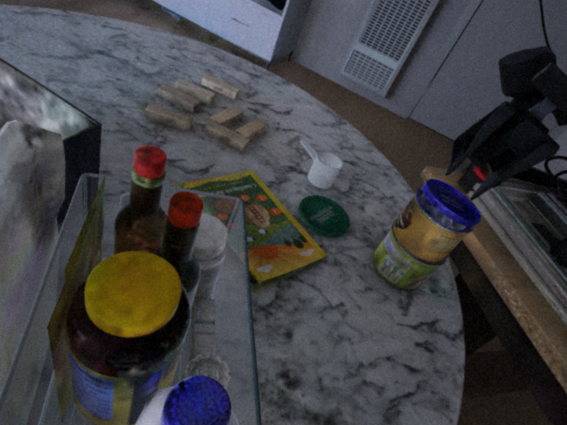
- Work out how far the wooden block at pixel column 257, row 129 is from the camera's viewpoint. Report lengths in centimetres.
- I'd say 69.9 centimetres.
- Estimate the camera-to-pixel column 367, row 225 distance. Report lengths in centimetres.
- Estimated at 63.2 centimetres.
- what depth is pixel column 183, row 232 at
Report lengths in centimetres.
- Depth: 28.0 centimetres.
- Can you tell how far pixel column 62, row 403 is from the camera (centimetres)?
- It's about 29.2 centimetres away.
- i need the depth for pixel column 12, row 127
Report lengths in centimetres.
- 21.3 centimetres.
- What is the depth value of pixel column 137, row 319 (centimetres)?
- 22.4 centimetres or so.
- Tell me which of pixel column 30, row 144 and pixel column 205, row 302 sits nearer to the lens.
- It looks like pixel column 30, row 144 is nearer.
